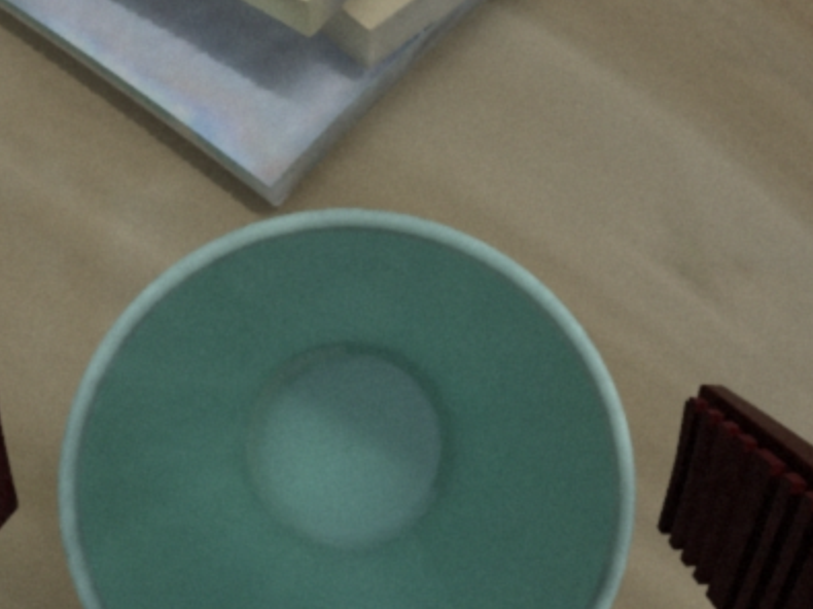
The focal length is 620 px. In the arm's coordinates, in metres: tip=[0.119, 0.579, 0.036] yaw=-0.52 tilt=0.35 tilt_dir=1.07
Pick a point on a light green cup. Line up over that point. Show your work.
Light green cup: at (322, 579)
Spot straight below the gripper: (346, 419)
Offset right in the image ~ -0.005 m
Offset up in the image ~ -0.039 m
Image right, in the arm's axes = (cos(yaw), sin(yaw)) = (cos(-0.52), sin(-0.52)) = (0.868, -0.497)
Image up, in the arm's axes = (-sin(yaw), cos(yaw)) = (0.497, 0.868)
Move = offset right * image right + offset up * image up = -0.005 * (0.868, -0.497) + (-0.039) * (0.497, 0.868) = (-0.024, -0.031) m
Goal = tip + move = (0.119, 0.579) + (-0.024, -0.031) = (0.095, 0.548) m
Distance to move = sqrt((-0.024)**2 + (-0.031)**2) = 0.039 m
Already lined up (within 0.02 m)? 0.039 >= 0.02, so no
